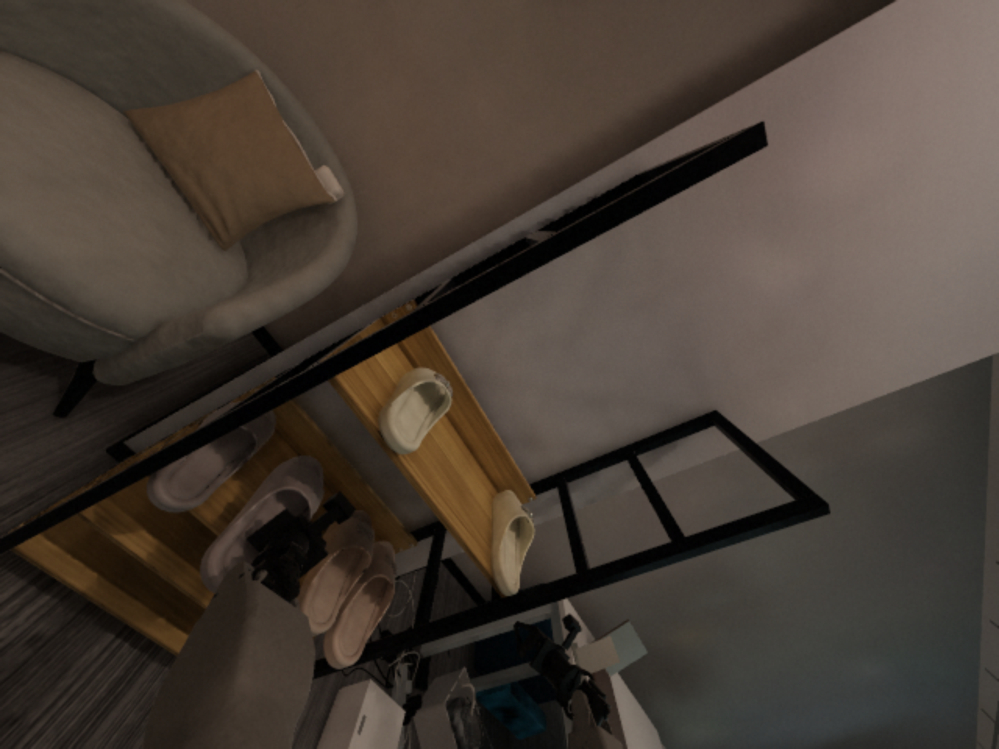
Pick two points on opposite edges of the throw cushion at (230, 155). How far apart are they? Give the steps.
Real size ≈ 33.9 cm
Edges: (181, 191), (282, 119)
Size in the image = sqrt((282 - 181)^2 + (191 - 119)^2) = 124 px
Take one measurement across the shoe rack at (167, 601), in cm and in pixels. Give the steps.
Real size ≈ 63.3 cm
Edges: (375, 320), (499, 619)
Size in the image = sqrt((499 - 375)^2 + (619 - 320)^2) = 324 px
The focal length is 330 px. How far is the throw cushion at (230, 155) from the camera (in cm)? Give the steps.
Distance from the camera = focal length * real size / size in the image = 330 * 33.9 / 124 = 90.2 cm
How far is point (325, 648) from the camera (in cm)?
66.0
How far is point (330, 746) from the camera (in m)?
0.986
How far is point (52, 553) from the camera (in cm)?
64.7
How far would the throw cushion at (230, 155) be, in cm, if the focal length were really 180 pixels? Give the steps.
Distance from the camera = focal length * real size / size in the image = 180 * 33.9 / 124 = 49.2 cm
